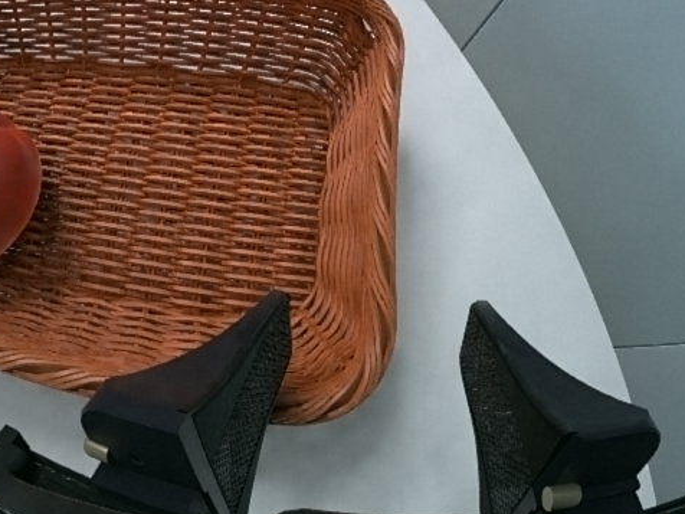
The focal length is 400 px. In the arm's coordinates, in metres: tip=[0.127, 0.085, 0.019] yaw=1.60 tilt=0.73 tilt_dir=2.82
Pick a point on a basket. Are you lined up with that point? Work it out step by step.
Basket: at (360, 147)
Spot straight below the gripper: (348, 321)
Error right in the image ≈ -0.001 m
Error up in the image ≈ 0.077 m
Image right, in the arm's axes = (cos(yaw), sin(yaw)) = (cos(1.60), sin(1.60)) = (-0.029, 1.000)
Image up, in the arm's axes = (-sin(yaw), cos(yaw)) = (-1.000, -0.029)
Move = error right × image right + error up × image up = -0.001 × (-0.029, 1.000) + 0.077 × (-1.000, -0.029) = (-0.077, -0.003) m
Goal = tip + move = (0.127, 0.085) + (-0.077, -0.003) = (0.050, 0.082) m
Length of the move = √((-0.077)² + (-0.003)²) = 0.077 m
Lined up (within 0.02 m)? 0.077 ≥ 0.02, so no
